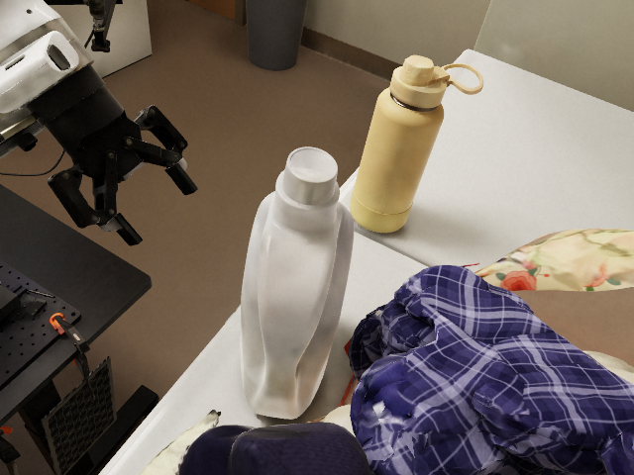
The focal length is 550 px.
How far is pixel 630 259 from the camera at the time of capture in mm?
494

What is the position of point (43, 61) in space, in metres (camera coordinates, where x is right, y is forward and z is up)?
(-0.228, 0.455, 0.146)

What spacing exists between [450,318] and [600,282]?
0.468 ft

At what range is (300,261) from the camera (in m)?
0.468

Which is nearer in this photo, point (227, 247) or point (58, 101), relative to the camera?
point (58, 101)

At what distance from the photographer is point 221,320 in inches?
79.81

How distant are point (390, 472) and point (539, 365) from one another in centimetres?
14.6

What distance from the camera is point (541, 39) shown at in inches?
50.51

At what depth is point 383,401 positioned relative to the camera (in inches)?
16.70

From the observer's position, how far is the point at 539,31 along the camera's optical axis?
4.186 ft

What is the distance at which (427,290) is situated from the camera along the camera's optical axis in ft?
1.667

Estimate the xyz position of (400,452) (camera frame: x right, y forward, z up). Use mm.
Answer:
(62, 403, -159)

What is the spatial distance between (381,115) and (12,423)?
159.3cm

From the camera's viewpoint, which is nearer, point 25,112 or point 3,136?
point 3,136

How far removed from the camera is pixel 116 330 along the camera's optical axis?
194.6 cm

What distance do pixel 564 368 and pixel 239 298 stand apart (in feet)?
5.732

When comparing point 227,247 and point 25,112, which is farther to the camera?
point 227,247
